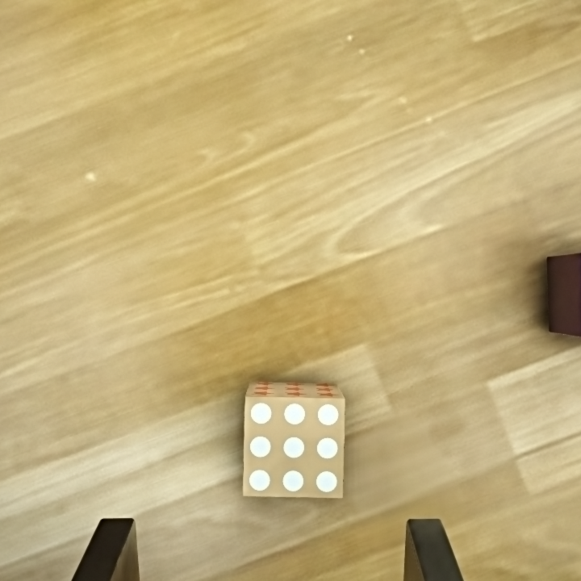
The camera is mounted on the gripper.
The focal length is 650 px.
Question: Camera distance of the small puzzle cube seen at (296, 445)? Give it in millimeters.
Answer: 189 mm or so.

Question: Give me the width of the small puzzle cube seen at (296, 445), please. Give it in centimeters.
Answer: I'd estimate 2.9 cm.

